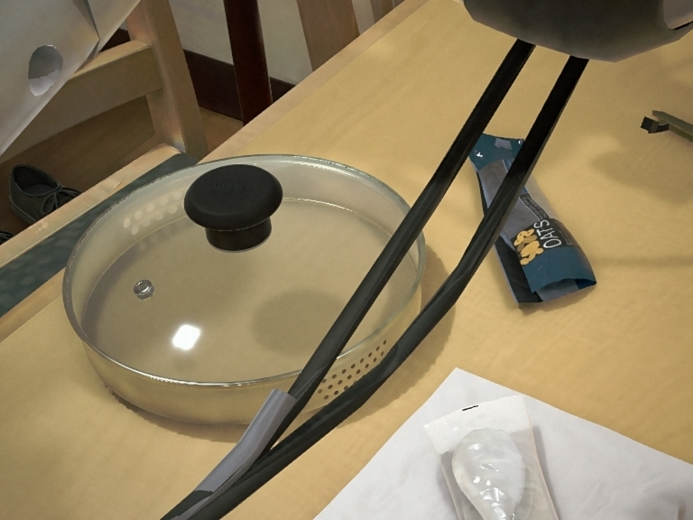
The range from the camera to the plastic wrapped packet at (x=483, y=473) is 70.2 cm.
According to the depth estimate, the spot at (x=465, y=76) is 102.3 cm from the camera.
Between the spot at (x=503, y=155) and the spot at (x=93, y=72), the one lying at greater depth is the spot at (x=93, y=72).
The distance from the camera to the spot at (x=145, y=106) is 247.5 cm.
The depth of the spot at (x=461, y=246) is 87.6 cm.
